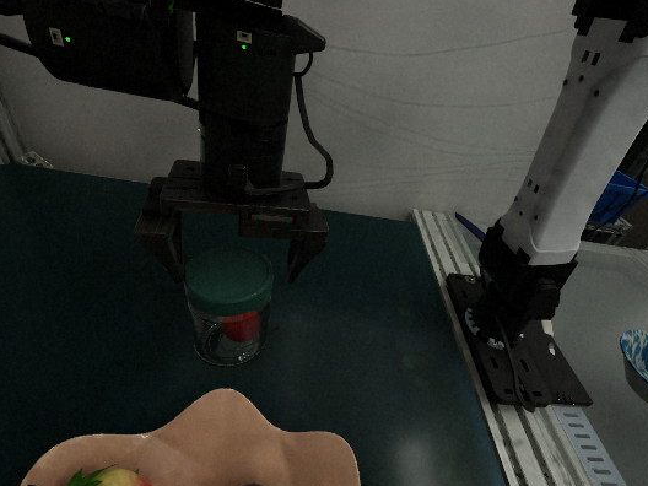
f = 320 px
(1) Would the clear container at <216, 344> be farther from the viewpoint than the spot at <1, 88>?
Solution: no
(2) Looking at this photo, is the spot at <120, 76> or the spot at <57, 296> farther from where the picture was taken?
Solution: the spot at <57, 296>
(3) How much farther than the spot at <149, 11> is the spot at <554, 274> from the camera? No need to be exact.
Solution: 17 centimetres
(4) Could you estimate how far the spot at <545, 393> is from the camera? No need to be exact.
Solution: 34 centimetres
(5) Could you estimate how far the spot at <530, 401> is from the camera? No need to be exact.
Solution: 32 centimetres
